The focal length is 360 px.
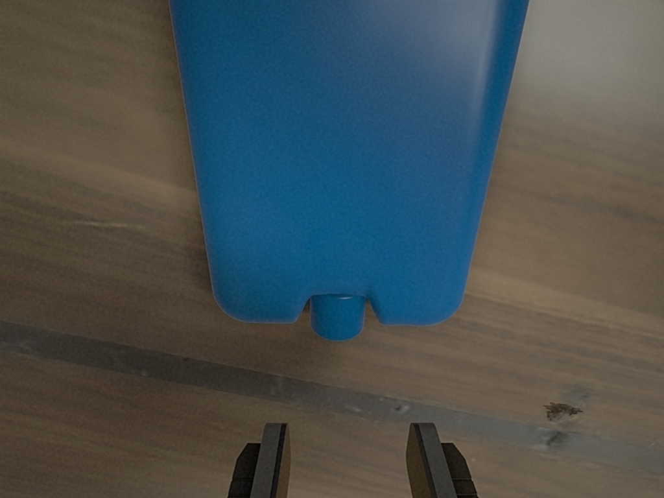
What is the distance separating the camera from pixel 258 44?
0.287 ft

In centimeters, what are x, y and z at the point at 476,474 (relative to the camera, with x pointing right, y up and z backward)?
(8.2, -12.8, -20.6)

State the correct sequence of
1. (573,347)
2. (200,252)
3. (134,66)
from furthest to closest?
(573,347) > (200,252) > (134,66)

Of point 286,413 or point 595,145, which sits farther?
point 286,413

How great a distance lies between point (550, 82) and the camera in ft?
0.376

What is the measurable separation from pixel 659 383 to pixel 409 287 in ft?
0.497

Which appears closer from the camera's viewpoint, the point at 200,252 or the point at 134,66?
the point at 134,66

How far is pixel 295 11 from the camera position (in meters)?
0.084

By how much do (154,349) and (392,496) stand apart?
163mm

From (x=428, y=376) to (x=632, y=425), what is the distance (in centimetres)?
11.4

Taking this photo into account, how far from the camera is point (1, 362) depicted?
16.8cm

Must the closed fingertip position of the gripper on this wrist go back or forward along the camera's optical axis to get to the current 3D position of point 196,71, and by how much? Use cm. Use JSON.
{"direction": "back", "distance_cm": 2.2}

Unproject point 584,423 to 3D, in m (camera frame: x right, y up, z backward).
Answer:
(0.130, -0.089, -0.186)

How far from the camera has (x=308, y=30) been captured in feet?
0.282

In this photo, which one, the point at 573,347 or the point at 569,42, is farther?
the point at 573,347

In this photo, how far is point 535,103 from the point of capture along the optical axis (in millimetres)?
117

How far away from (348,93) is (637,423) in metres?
0.221

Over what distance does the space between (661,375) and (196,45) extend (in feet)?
0.764

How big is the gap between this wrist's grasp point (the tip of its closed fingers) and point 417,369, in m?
0.066

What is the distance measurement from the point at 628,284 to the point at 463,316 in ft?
0.219

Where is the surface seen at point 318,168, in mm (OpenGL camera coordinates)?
(-4, 22, -101)

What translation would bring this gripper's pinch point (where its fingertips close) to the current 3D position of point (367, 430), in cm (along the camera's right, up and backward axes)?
(1.3, -3.0, -7.6)

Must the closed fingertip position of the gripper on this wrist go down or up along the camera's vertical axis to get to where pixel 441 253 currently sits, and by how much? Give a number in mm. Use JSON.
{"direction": "up", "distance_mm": 63}

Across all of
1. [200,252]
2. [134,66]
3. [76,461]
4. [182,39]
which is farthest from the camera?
[76,461]

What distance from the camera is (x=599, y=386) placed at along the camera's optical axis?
17.5 cm

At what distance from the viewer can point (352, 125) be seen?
96mm

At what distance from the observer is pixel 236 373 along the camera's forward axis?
0.171 metres
